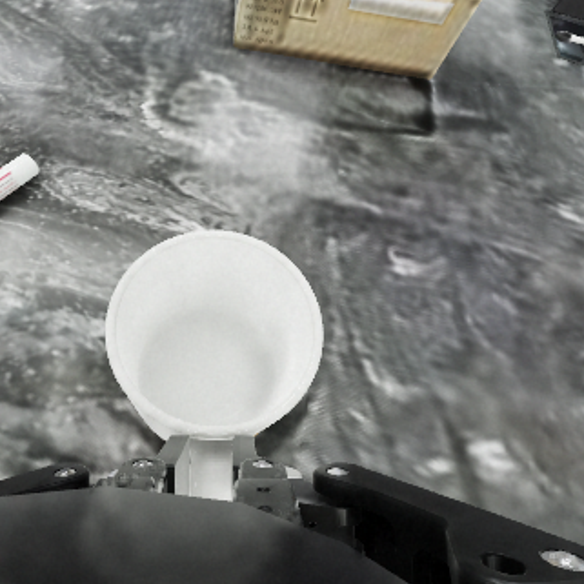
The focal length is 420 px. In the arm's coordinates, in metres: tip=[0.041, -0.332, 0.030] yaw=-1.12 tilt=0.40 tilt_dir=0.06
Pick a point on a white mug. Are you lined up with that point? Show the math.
White mug: at (197, 372)
Where the gripper would land: (209, 465)
Gap right in the picture ≈ 0.000 m
Gap up in the picture ≈ 0.058 m
Picture right, in the arm's axes = (cos(yaw), sin(yaw)) = (cos(-1.12), sin(-1.12)) = (0.436, -0.900)
Picture up, in the arm's axes = (-sin(yaw), cos(yaw)) = (0.900, 0.436)
Move = gap right · picture right + gap up · picture up = 0.000 · (0.436, -0.900) + 0.058 · (0.900, 0.436) = (0.052, 0.025) m
Goal = tip + move = (0.041, -0.332) + (0.052, 0.025) = (0.093, -0.307) m
Length of the move = √(0.052² + 0.025²) = 0.058 m
Lined up (within 0.02 m)? 0.058 ≥ 0.02, so no
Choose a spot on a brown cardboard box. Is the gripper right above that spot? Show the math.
Brown cardboard box: at (379, 13)
Where the gripper would land: (209, 465)
Gap right in the picture ≈ 0.163 m
Gap up in the picture ≈ 0.413 m
Picture right, in the arm's axes = (cos(yaw), sin(yaw)) = (cos(-1.12), sin(-1.12)) = (0.436, -0.900)
Picture up, in the arm's axes = (-sin(yaw), cos(yaw)) = (0.900, 0.436)
Move = gap right · picture right + gap up · picture up = 0.163 · (0.436, -0.900) + 0.413 · (0.900, 0.436) = (0.443, 0.033) m
Goal = tip + move = (0.041, -0.332) + (0.443, 0.033) = (0.484, -0.299) m
Length of the move = √(0.443² + 0.033²) = 0.444 m
Lined up (within 0.02 m)? 0.444 ≥ 0.02, so no
